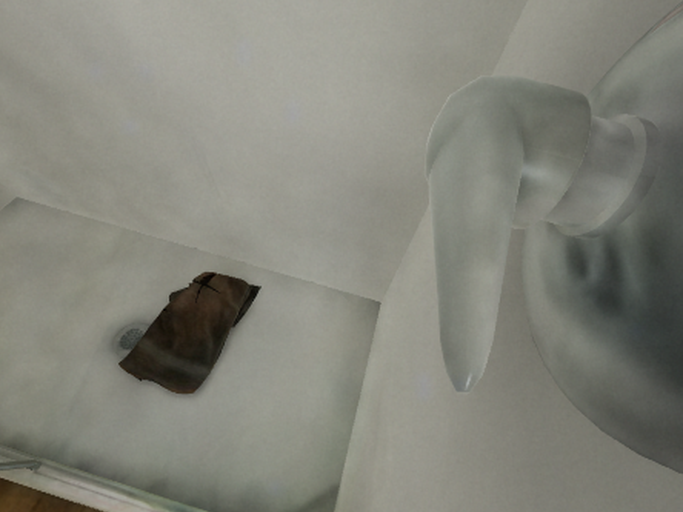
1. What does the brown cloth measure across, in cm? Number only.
22.8
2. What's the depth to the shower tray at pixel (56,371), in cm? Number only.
91.3
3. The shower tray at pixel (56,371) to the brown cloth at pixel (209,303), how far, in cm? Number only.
46.9
